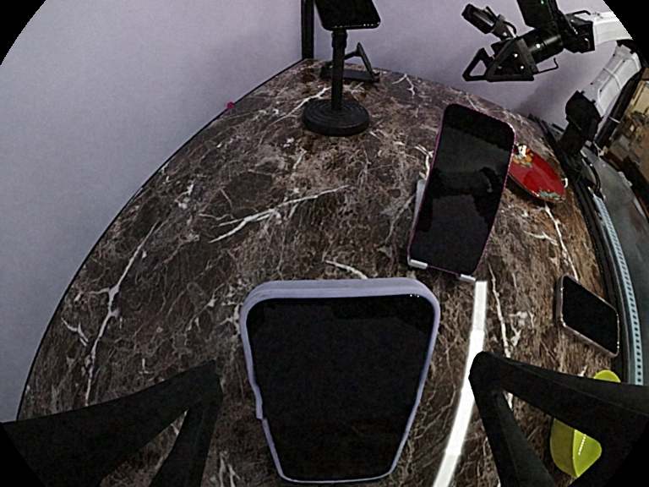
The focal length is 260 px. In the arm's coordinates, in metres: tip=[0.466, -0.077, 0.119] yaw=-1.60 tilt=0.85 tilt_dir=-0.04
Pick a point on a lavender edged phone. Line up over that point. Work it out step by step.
Lavender edged phone: pixel (346, 415)
Spot straight below the gripper: (347, 385)
Gap right in the picture ≈ 0.000 m
Gap up in the picture ≈ -0.015 m
Picture right, in the arm's axes = (cos(yaw), sin(yaw)) = (cos(-1.60), sin(-1.60)) = (-0.029, -1.000)
Picture up, in the arm's axes = (-sin(yaw), cos(yaw)) = (1.000, -0.029)
Move = gap right × picture right + gap up × picture up = 0.000 × (-0.029, -1.000) + (-0.015) × (1.000, -0.029) = (-0.015, 0.000) m
New position = tip + move = (0.466, -0.077) + (-0.015, 0.000) = (0.451, -0.077) m
Distance to move = √((-0.015)² + 0.000²) = 0.015 m
Already lined up (within 0.02 m)? 0.015 < 0.02, so yes
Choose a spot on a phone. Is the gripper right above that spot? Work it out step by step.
Phone: pixel (456, 195)
Spot straight below the gripper: (347, 385)
Gap right in the picture ≈ 0.104 m
Gap up in the picture ≈ 0.139 m
Picture right, in the arm's axes = (cos(yaw), sin(yaw)) = (cos(-1.60), sin(-1.60)) = (-0.029, -1.000)
Picture up, in the arm's axes = (-sin(yaw), cos(yaw)) = (1.000, -0.029)
Move = gap right × picture right + gap up × picture up = 0.104 × (-0.029, -1.000) + 0.139 × (1.000, -0.029) = (0.136, -0.108) m
New position = tip + move = (0.466, -0.077) + (0.136, -0.108) = (0.602, -0.185) m
Distance to move = √(0.136² + (-0.108)²) = 0.174 m
Lined up (within 0.02 m)? 0.174 ≥ 0.02, so no
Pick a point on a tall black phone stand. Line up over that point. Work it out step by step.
Tall black phone stand: pixel (351, 116)
Spot straight below the gripper: (347, 385)
Gap right in the picture ≈ 0.033 m
Gap up in the picture ≈ 0.361 m
Picture right, in the arm's axes = (cos(yaw), sin(yaw)) = (cos(-1.60), sin(-1.60)) = (-0.029, -1.000)
Picture up, in the arm's axes = (-sin(yaw), cos(yaw)) = (1.000, -0.029)
Move = gap right × picture right + gap up × picture up = 0.033 × (-0.029, -1.000) + 0.361 × (1.000, -0.029) = (0.360, -0.043) m
New position = tip + move = (0.466, -0.077) + (0.360, -0.043) = (0.826, -0.120) m
Distance to move = √(0.360² + (-0.043)²) = 0.363 m
Already lined up (within 0.02 m)? 0.363 ≥ 0.02, so no
